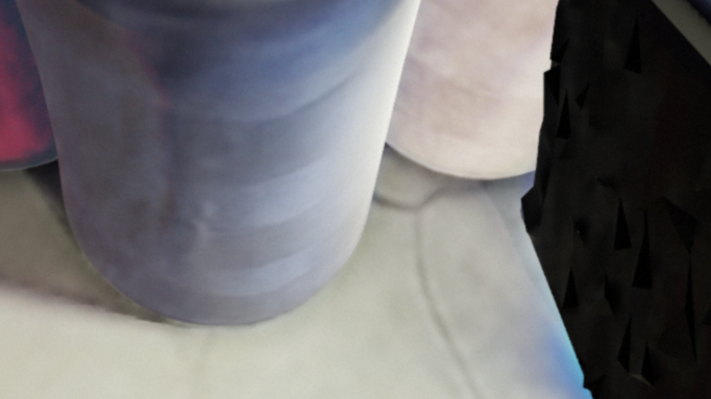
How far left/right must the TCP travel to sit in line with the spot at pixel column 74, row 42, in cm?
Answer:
left by 1.3 centimetres
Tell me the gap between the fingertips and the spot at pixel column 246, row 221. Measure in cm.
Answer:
approximately 4.3 centimetres
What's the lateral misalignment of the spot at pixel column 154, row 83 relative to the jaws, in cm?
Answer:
left by 0.6 centimetres
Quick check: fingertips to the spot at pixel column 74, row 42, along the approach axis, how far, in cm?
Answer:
approximately 0.6 centimetres
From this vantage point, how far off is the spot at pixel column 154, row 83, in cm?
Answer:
approximately 9.5 centimetres
